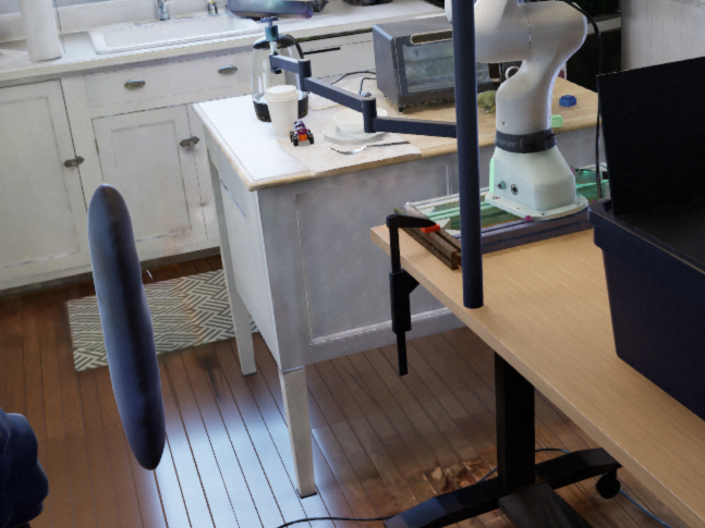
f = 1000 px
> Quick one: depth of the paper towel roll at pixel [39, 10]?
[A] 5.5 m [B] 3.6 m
[B]
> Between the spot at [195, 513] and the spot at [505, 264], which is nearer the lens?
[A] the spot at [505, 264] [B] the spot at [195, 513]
[A]
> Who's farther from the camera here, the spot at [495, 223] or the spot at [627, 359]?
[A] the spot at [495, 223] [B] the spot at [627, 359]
[A]
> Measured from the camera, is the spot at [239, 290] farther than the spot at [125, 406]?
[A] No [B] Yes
[B]
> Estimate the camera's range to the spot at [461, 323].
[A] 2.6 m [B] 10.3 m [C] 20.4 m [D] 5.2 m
[A]
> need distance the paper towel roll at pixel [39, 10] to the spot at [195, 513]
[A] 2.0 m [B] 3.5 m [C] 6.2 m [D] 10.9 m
[A]
